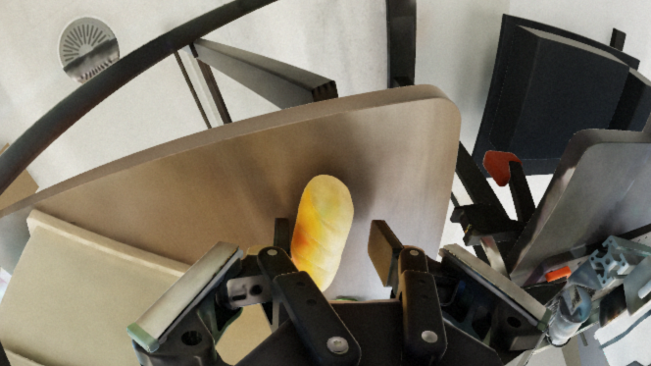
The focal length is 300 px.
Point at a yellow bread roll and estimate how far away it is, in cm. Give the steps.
Location: (308, 242)
Endpoints: (295, 224), (345, 239)
Size in the image = √((345 − 295)² + (239 − 224)²) = 52 px
True size ≈ 2.8 cm
Depth = focal length × true size / size in the image = 300 × 2.8 / 52 = 16.2 cm
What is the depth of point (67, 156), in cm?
95.9
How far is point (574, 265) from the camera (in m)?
0.215
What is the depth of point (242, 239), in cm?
19.4
